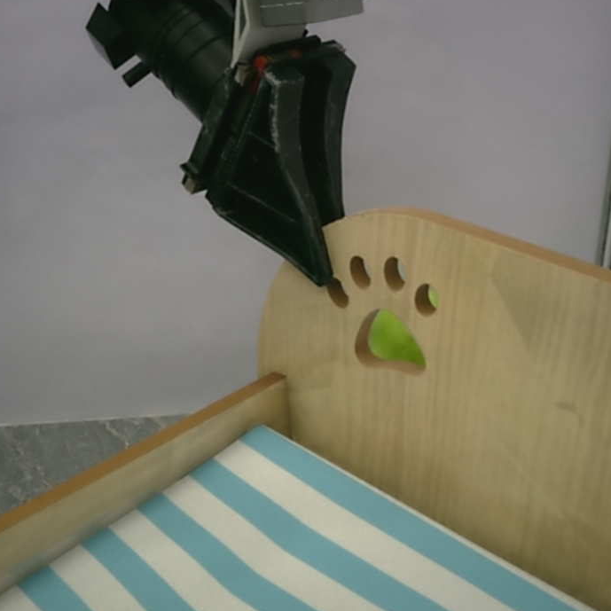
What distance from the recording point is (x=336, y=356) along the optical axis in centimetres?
58.8

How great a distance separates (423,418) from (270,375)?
116mm

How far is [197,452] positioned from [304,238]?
14.1 centimetres

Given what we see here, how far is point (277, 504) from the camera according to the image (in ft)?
1.829

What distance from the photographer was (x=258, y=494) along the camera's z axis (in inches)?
22.22

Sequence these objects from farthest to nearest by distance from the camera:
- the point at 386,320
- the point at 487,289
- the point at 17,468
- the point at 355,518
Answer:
the point at 386,320, the point at 17,468, the point at 355,518, the point at 487,289

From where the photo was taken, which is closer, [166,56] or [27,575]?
[27,575]

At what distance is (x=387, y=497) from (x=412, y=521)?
2.3 cm

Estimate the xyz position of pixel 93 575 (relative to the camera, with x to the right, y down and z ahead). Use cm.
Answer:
(-11.0, 13.9, 51.3)

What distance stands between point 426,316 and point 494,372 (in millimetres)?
48

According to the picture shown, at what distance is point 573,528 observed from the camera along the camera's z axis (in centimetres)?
50.8

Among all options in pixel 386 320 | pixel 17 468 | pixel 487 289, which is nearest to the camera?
pixel 487 289

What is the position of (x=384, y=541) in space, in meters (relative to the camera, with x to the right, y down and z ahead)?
(0.042, 0.126, 0.529)

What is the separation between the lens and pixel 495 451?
0.527 m

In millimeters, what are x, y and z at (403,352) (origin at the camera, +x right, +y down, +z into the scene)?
(80, 38, 812)

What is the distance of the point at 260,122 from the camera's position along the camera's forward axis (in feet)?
1.771

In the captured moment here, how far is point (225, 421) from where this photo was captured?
0.594 metres

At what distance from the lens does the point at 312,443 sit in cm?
63.2

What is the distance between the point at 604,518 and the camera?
492 millimetres

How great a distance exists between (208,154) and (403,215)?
131 mm

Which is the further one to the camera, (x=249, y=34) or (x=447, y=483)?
(x=447, y=483)

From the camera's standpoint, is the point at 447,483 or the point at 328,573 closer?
the point at 328,573

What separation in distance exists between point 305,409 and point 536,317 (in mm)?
193
